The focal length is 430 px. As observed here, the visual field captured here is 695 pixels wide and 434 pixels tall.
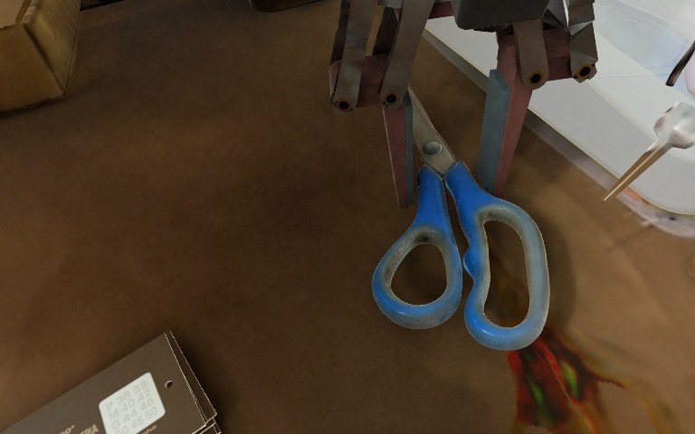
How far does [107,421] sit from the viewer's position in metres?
0.17

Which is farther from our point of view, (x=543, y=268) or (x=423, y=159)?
(x=423, y=159)

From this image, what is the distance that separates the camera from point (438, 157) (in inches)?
9.09

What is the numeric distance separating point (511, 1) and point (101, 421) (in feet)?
0.68

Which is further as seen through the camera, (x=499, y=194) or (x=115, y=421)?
(x=499, y=194)

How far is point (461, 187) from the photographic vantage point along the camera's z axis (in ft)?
0.69

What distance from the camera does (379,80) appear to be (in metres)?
0.17

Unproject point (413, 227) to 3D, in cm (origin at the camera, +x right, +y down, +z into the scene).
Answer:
(3.0, 0.5, 19.8)

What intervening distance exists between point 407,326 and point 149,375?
4.42 inches

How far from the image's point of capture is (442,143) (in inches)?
9.39

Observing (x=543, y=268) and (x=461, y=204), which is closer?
(x=543, y=268)

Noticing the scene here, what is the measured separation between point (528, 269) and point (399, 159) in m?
0.07

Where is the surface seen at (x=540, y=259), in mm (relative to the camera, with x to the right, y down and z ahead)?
(79, 18, 178)

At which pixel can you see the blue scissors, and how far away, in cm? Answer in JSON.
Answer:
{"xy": [490, 209], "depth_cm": 20.2}

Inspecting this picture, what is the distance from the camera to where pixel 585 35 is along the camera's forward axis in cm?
15.6

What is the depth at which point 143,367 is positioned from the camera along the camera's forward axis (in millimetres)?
189

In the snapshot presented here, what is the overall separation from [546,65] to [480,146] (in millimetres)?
60

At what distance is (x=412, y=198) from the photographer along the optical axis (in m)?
0.22
